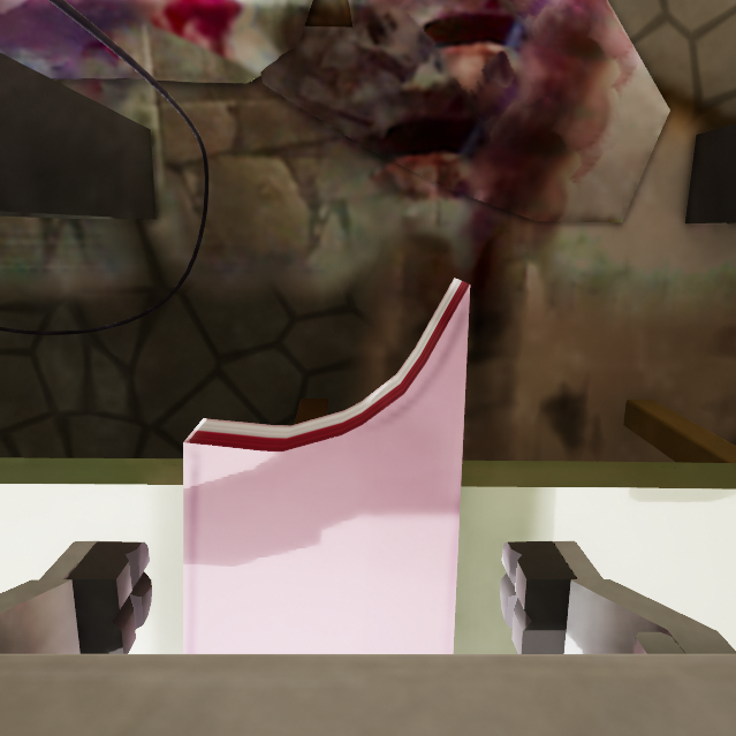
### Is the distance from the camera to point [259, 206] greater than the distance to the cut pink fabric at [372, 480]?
Yes.

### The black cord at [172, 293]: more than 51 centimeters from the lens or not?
Yes.

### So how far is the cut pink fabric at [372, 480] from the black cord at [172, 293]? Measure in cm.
95.3 centimeters.

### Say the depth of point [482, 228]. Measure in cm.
101.7 centimeters.

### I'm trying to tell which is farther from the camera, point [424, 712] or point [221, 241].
Point [221, 241].

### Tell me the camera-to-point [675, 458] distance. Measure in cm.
92.8 centimeters.

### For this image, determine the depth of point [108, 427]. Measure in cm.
107.0 centimeters.

